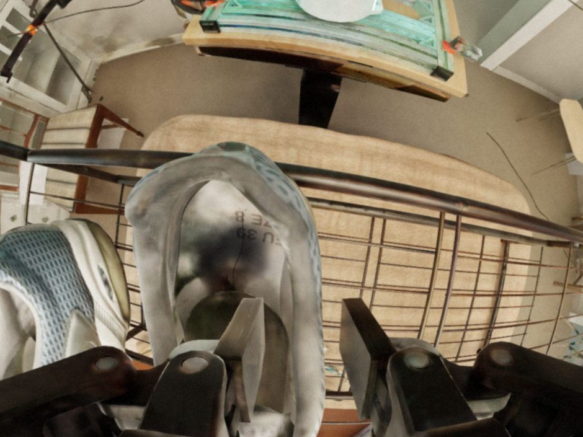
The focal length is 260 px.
Input: What is the true 3D distance from the black shoe rack @ (305, 179) to the wooden chair @ (59, 134)?
Output: 52.5in
Input: I'm trying to figure out how much farther back the wooden chair @ (59, 134) is than the spot at pixel (358, 408). Any idea?
Output: 29.9in
Input: Along the viewing direction, how far away is the black shoe rack @ (305, 179)?
Output: 6.2in
Input: What is the distance between the camera and the spot at pixel (19, 157)?
Output: 5.7in
Input: Which has more distance from the camera: the spot at pixel (309, 410) or the spot at pixel (328, 95)?
Output: the spot at pixel (328, 95)
Input: does the spot at pixel (110, 330) sit closer to the lens than the spot at pixel (368, 204) does
Output: yes
Input: Has the spot at pixel (307, 255) got more than 5in of space between it and the camera?
Output: no
